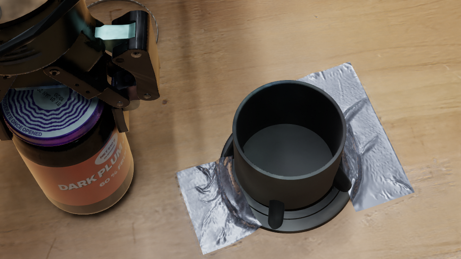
For the dark grey jar holder near (269, 151), the width is 4.4 inches.
In camera coordinates, the dark grey jar holder near (269, 151) has a depth of 25.4 inches.
Based on the photo, the length of the dark grey jar holder near (269, 151) is estimated at 6.5 inches.
